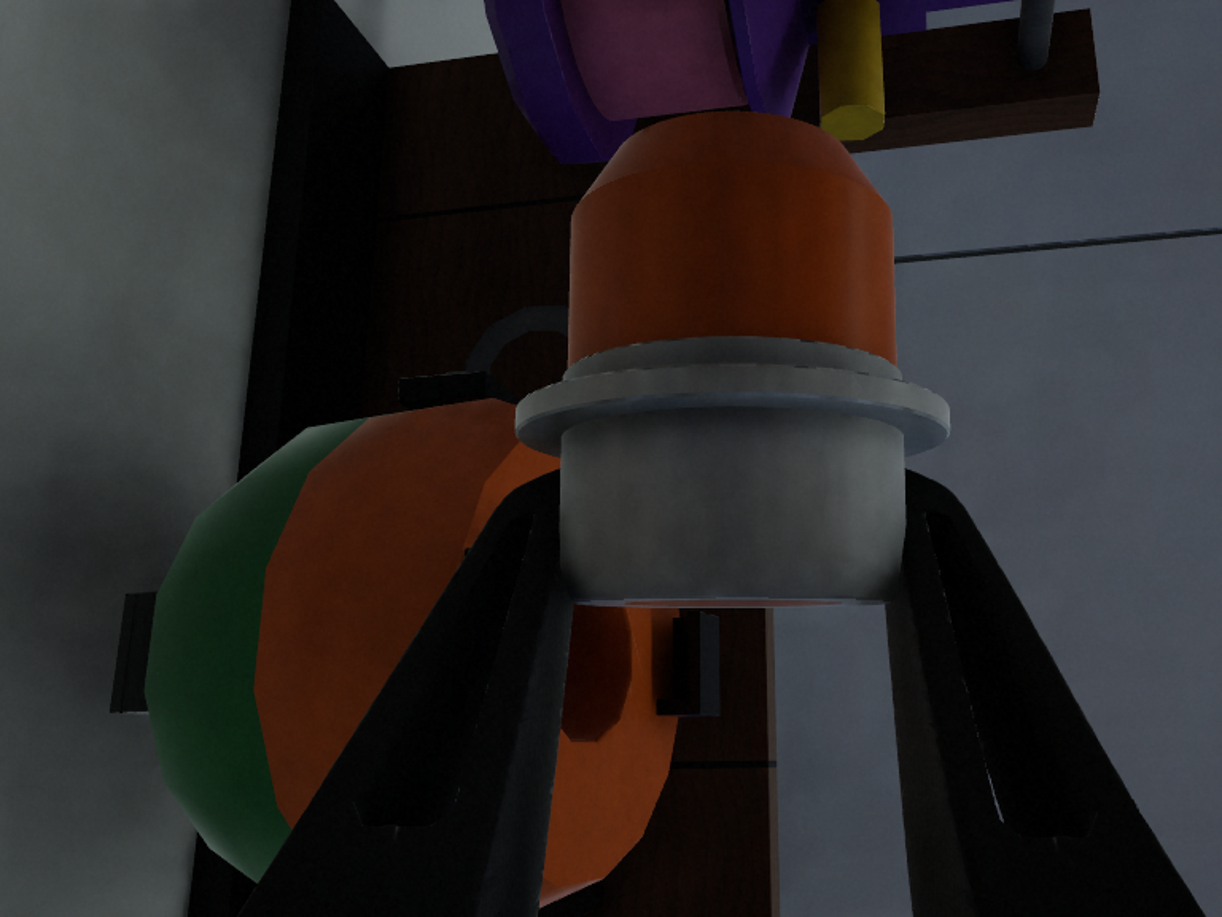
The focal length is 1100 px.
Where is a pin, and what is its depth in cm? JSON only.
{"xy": [850, 88], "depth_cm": 29.0}
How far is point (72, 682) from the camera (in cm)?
26.0
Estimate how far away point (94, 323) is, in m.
0.274
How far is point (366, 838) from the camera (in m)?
0.081
